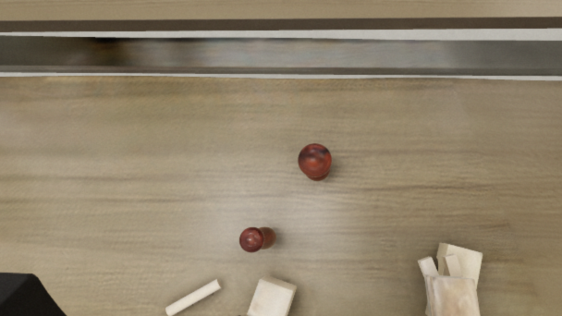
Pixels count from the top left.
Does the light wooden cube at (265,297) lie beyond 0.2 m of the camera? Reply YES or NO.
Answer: YES
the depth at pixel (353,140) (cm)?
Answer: 37.1 cm
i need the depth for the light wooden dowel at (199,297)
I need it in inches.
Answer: 14.2 in
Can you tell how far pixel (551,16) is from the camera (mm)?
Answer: 237 mm
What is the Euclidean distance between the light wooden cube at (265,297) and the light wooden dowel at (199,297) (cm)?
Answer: 6.4 cm
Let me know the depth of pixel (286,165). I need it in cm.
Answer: 37.6 cm
